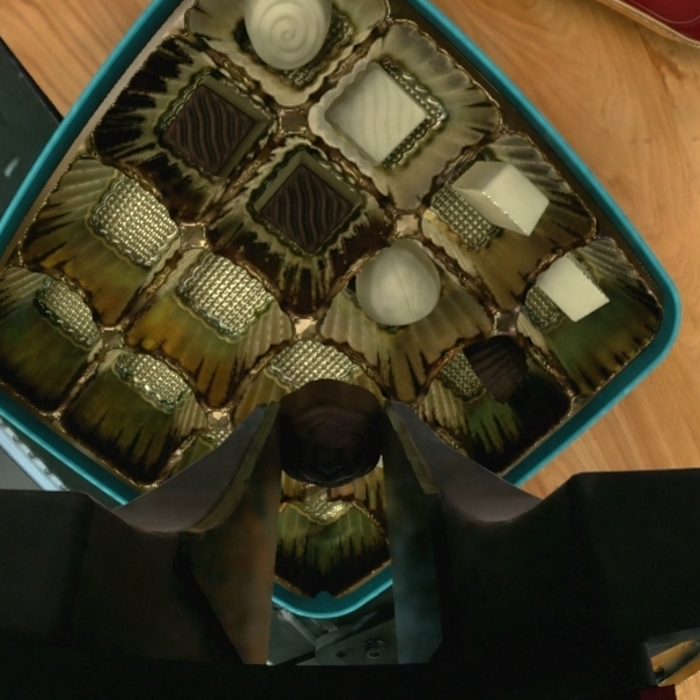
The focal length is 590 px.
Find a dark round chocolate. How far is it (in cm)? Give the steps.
Location: (346, 451)
Edges: (328, 378), (332, 488)
Size in pixels = √((332 − 328)² + (488 − 378)²) = 110 px
True size ≈ 2.7 cm
Depth = focal length × true size ÷ size in pixels = 590 × 2.7 ÷ 110 = 14.5 cm
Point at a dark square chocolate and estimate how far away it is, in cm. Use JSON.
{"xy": [296, 204], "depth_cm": 18.8}
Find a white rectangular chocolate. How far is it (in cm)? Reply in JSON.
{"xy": [479, 188], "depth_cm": 16.8}
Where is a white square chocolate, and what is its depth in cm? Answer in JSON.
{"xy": [371, 124], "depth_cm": 17.5}
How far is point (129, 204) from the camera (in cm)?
20.4
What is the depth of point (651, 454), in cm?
25.5
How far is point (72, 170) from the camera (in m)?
0.156
